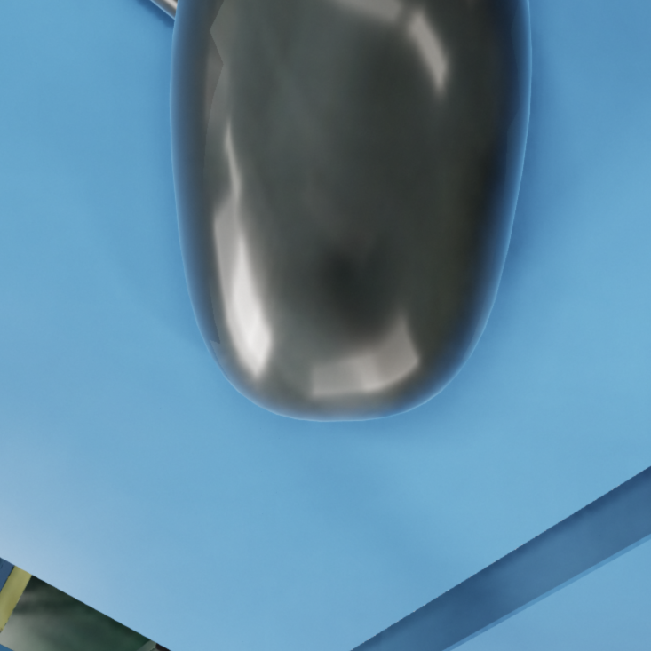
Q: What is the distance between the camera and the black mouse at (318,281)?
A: 0.120 m
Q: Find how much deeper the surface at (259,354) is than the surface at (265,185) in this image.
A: 0.025 m
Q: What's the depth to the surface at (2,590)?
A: 1.166 m
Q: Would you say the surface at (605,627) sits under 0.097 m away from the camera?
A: no
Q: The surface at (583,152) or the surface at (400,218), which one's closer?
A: the surface at (400,218)
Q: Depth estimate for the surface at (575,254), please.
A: 0.163 m
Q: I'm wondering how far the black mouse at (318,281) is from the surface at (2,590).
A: 1.215 m
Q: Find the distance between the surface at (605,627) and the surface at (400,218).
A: 0.167 m
